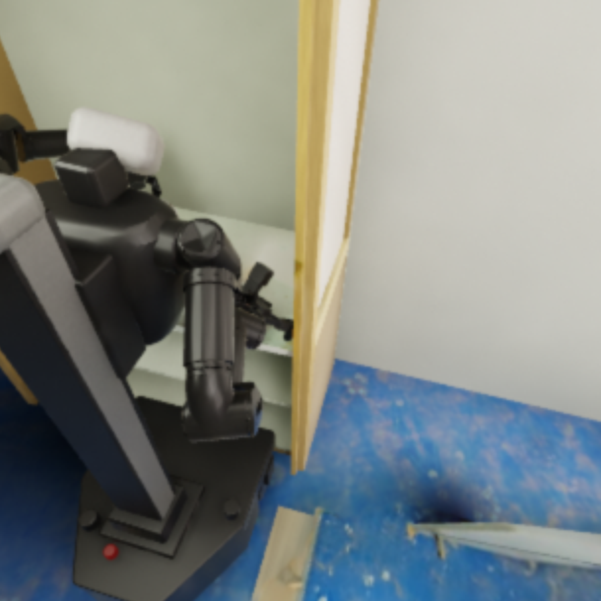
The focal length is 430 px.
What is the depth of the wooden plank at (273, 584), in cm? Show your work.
Real span ≈ 16.9 cm
Endpoints: (256, 580), (303, 593)
Span in the image = √((303 − 256)² + (593 − 580)²) = 49 px
Distance = focal length × real span / span in the image = 430 × 16.9 / 49 = 148.3 cm
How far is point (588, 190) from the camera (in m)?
1.35
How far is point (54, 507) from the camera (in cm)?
162.6
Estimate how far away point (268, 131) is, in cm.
141.2
